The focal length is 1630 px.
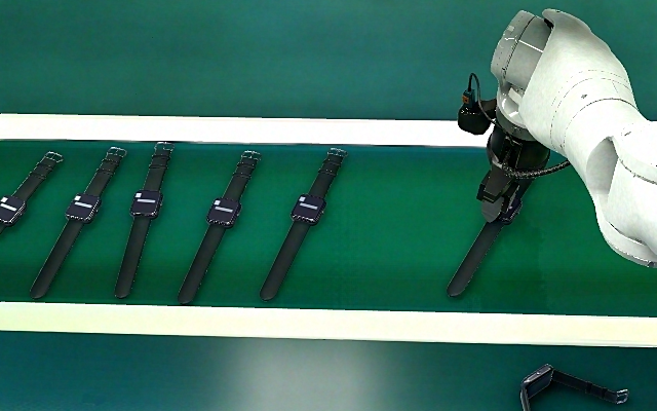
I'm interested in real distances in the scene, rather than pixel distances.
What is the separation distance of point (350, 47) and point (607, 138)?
0.722 meters

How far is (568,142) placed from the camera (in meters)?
1.574

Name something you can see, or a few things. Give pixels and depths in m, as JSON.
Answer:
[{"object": "bent black watch", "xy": [526, 390], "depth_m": 1.772}]

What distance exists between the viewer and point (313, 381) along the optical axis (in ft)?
6.007

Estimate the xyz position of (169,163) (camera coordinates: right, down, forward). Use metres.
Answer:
(-0.201, -0.053, 2.065)

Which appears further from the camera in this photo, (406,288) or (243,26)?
(243,26)

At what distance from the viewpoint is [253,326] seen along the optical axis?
188.5 cm

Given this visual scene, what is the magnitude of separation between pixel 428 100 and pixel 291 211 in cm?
25.1

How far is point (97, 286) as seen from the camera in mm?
1942

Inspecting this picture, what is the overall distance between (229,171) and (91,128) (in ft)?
0.650

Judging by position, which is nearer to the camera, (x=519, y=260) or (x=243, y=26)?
(x=519, y=260)

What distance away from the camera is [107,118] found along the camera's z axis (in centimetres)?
211.8

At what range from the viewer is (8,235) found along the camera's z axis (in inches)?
78.82

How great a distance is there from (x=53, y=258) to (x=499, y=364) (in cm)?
55.3

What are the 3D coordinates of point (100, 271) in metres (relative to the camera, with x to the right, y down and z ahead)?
(-0.274, 0.079, 1.956)

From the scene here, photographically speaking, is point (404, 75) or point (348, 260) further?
point (404, 75)

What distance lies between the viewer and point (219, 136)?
82.13 inches

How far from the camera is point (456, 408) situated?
1796 mm
